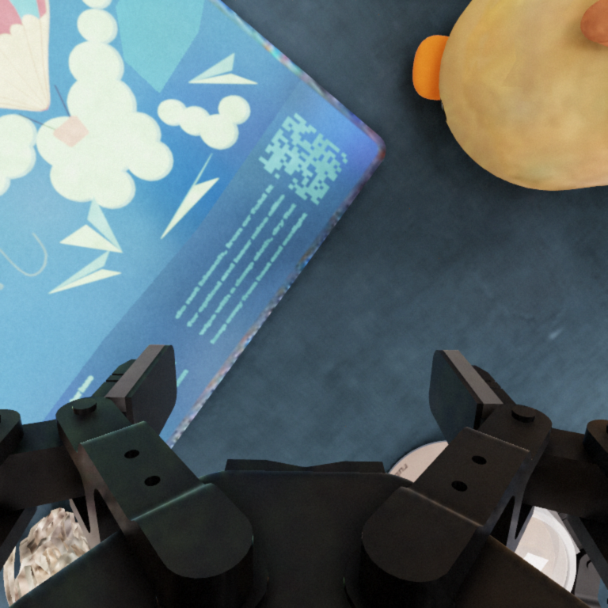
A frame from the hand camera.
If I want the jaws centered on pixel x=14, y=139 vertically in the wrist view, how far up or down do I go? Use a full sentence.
To line the gripper up with pixel x=14, y=139 in its own frame, it must move 3.0in up.
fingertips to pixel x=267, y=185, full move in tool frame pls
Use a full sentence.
Reaching pixel x=267, y=185 means the fingers travel 0.7in left, 2.2in up and 3.3in forward.
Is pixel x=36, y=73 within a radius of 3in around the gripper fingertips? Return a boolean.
false
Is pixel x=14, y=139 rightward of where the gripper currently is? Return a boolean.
false
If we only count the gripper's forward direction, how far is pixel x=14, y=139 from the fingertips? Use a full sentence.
The approach-axis offset between the TCP and pixel x=14, y=139 is 2.8in.
